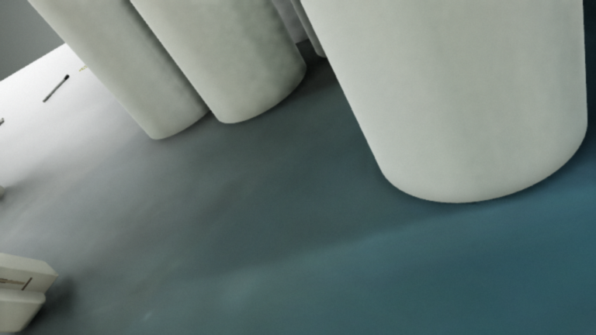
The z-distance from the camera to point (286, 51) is 275 mm.
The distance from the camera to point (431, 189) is 146 mm.
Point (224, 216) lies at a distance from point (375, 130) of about 104 mm.
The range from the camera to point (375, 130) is 143 mm.
